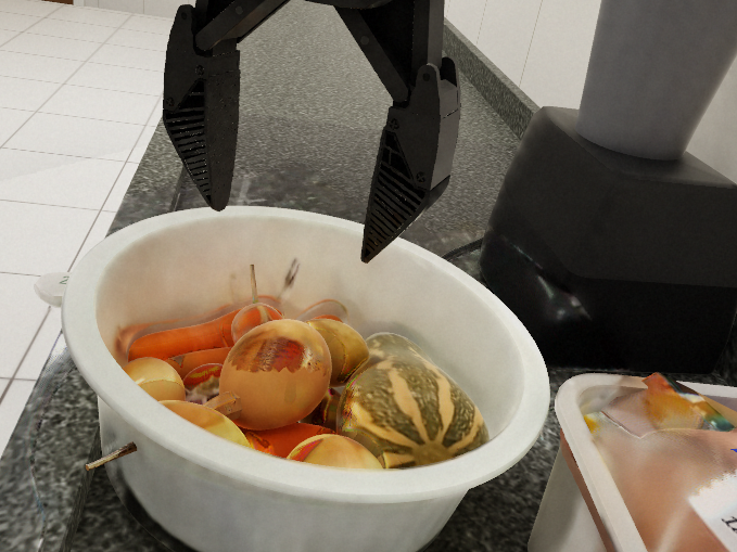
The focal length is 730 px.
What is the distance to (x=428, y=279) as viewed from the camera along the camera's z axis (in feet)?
1.59

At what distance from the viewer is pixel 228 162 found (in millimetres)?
368

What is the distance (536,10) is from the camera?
1.15 meters

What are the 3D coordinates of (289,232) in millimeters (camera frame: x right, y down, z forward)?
(-53, -29, 492)

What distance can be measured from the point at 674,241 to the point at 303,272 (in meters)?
0.27

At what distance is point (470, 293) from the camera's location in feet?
1.52

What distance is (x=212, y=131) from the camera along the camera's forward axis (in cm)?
34.8

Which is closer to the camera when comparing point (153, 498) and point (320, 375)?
point (153, 498)

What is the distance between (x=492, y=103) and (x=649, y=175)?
0.75 meters

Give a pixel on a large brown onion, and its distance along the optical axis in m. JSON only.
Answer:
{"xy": [272, 389], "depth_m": 0.375}

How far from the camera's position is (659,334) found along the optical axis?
566mm

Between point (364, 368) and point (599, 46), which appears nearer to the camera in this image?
point (364, 368)

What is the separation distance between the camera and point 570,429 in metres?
0.34

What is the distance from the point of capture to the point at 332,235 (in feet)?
1.63

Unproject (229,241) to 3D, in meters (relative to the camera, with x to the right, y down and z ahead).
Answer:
(-0.091, -0.023, 0.477)

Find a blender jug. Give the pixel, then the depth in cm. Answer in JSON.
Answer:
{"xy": [675, 22], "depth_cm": 51.5}

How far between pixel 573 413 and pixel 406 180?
136 millimetres

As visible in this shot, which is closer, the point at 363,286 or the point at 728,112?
the point at 363,286

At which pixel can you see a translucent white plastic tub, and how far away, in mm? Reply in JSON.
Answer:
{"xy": [619, 521], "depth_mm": 289}

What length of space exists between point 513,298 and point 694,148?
252 millimetres
